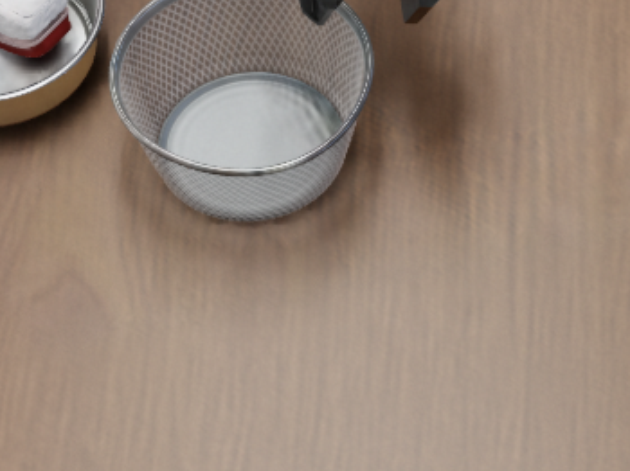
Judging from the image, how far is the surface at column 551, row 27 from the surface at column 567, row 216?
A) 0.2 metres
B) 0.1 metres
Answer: B) 0.1 metres
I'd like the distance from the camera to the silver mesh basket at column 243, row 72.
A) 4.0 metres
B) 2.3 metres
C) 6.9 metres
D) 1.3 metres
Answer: D) 1.3 metres
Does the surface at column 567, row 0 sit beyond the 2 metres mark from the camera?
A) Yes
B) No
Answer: B) No
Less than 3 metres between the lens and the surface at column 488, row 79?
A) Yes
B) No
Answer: A) Yes
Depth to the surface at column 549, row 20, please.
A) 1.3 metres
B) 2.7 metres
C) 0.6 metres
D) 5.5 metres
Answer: A) 1.3 metres
